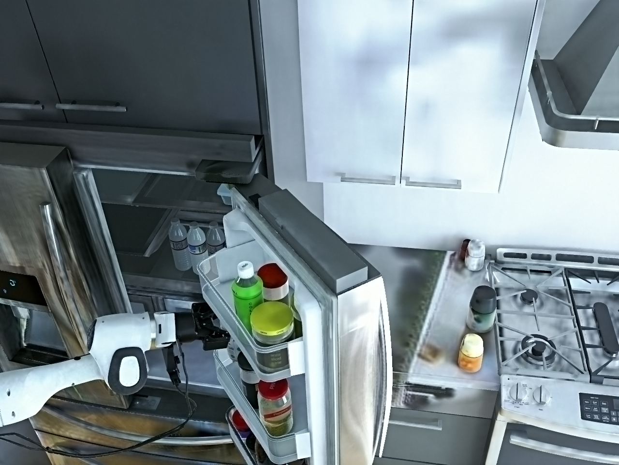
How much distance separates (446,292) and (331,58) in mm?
1019

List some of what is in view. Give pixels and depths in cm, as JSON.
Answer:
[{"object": "jar", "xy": [486, 305], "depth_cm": 206.2}, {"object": "open fridge door", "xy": [328, 400], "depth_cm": 132.7}]

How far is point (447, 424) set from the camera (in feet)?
7.099

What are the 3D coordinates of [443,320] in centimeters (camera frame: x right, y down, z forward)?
(47.4, 31.1, 219.0)

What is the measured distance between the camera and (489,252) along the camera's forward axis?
246.3 cm

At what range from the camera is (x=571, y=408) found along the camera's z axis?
1896mm

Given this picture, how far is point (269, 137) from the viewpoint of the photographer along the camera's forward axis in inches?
57.18

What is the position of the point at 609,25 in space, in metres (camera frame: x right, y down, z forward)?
(0.827, -0.569, 1.704)

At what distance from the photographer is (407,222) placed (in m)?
2.442

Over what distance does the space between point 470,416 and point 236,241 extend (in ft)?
3.781

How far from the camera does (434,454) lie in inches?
89.87

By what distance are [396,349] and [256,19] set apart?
48.82 inches

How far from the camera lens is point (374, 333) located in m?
1.255

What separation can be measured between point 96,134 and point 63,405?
1039mm

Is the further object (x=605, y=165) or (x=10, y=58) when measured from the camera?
(x=605, y=165)

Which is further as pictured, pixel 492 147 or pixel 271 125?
pixel 492 147

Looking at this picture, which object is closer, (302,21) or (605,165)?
(302,21)

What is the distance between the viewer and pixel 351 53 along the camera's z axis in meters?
1.696
